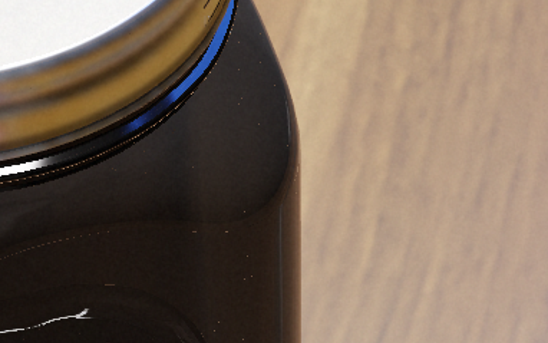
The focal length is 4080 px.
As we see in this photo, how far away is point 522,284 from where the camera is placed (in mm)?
691

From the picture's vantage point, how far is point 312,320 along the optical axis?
685 millimetres

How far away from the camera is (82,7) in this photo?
0.544m

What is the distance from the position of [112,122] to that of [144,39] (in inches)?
0.48

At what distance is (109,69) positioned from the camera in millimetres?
544

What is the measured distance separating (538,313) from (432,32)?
73 millimetres

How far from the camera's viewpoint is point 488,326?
2.244 feet

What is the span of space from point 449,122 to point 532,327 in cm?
5.2

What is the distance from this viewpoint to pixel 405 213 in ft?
2.310

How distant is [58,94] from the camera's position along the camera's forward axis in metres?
0.541

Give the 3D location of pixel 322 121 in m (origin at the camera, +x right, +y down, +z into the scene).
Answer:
(0.008, -0.009, 0.721)

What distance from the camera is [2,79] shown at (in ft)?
1.756

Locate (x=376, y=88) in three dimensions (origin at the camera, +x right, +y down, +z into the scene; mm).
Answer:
(18, -15, 728)

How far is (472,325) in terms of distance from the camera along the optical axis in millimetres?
684

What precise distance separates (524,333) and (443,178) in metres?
0.040

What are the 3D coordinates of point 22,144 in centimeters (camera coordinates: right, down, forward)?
(-3.4, -0.4, 54.4)
